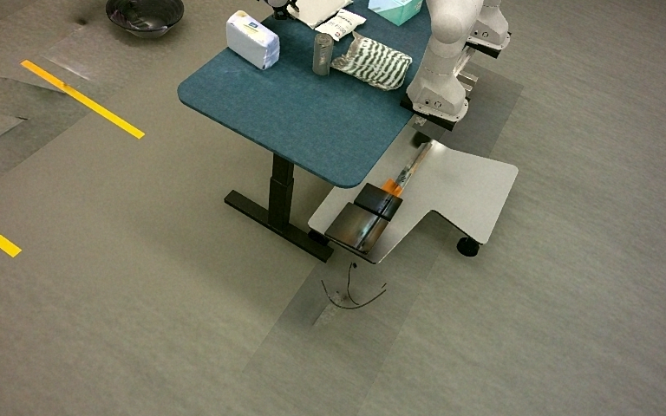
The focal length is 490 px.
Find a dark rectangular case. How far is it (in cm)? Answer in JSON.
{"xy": [363, 224], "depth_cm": 207.2}
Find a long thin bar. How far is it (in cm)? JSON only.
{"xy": [418, 159], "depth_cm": 232.3}
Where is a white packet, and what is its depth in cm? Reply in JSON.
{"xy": [349, 22], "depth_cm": 189.3}
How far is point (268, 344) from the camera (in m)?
1.919
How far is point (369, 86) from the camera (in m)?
1.759
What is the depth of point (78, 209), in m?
2.146
